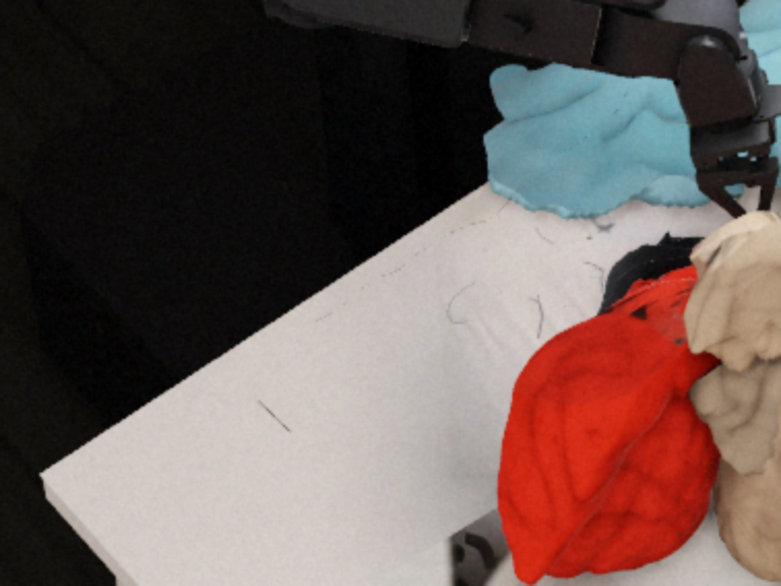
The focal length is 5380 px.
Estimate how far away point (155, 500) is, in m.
4.320
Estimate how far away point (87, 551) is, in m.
5.231
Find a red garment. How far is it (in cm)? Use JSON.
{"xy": [641, 471], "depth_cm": 420.3}
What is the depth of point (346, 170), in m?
5.101
